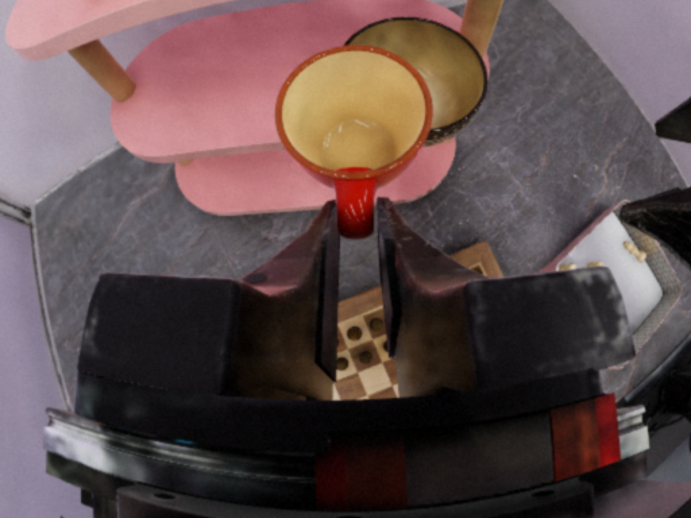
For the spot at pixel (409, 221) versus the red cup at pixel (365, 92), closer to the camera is the red cup at pixel (365, 92).
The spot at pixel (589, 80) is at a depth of 19.3 inches.
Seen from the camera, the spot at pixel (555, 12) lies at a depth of 20.6 inches.
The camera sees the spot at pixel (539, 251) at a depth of 17.8 inches.
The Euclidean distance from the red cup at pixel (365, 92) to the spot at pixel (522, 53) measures 20.4 inches.
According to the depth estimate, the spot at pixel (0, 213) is 19.0 inches from the camera.
